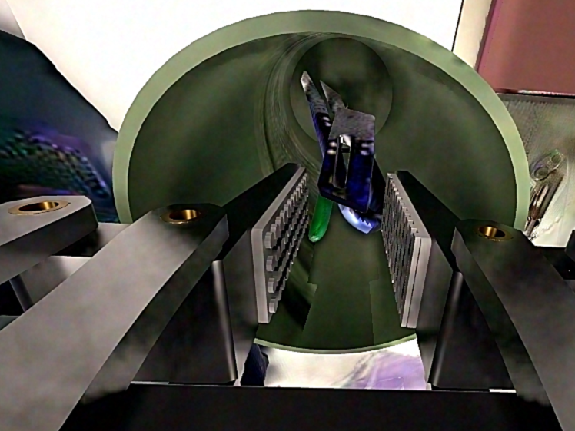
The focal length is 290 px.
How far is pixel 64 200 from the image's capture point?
56 millimetres

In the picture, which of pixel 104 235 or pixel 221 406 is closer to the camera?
pixel 221 406

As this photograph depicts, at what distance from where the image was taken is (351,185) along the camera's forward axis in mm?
116

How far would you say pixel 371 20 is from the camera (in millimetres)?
42

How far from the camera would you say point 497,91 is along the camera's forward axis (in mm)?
167

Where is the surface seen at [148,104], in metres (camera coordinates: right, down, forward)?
(-0.021, -0.019, 0.058)

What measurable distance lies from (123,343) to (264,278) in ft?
0.114

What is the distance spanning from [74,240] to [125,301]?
1.03 inches

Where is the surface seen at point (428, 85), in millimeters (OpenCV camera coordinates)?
(50, -44, 91)

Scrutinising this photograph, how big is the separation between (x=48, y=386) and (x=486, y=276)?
0.122ft

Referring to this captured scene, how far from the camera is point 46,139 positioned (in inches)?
9.93

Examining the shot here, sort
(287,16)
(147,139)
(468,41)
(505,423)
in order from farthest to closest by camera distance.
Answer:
1. (468,41)
2. (147,139)
3. (287,16)
4. (505,423)

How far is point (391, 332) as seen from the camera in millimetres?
89

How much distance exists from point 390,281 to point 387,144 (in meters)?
0.108

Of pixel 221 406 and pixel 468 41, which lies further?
pixel 468 41

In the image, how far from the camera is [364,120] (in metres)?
0.142

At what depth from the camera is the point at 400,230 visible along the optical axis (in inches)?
2.65

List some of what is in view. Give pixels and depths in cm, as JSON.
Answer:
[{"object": "green stick", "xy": [319, 210], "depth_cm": 13.1}]
